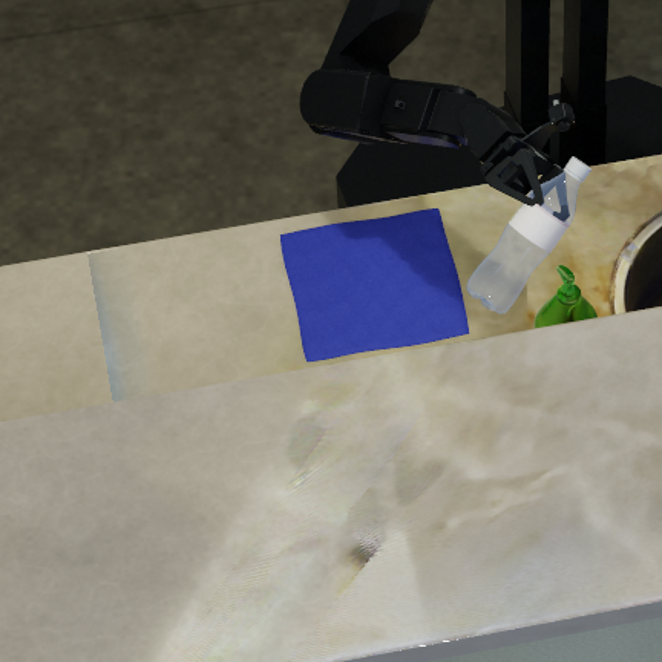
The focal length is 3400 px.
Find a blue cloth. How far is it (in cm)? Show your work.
Location: (360, 293)
Endpoints: (294, 300), (456, 268)
Apparent span = sqrt((456 - 294)^2 + (300 - 268)^2) = 165 px
Real span ≈ 23.5 cm
Depth = focal length * real span / apparent span = 3400 * 23.5 / 165 = 484.2 cm
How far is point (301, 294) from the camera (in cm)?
480.7
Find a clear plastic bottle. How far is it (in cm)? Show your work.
Location: (515, 253)
Endpoints: (482, 304), (572, 176)
Apparent span = sqrt((572 - 482)^2 + (304 - 176)^2) = 156 px
Real span ≈ 20.7 cm
Depth = focal length * real span / apparent span = 3400 * 20.7 / 156 = 451.2 cm
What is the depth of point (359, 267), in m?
4.840
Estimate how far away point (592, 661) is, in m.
4.444
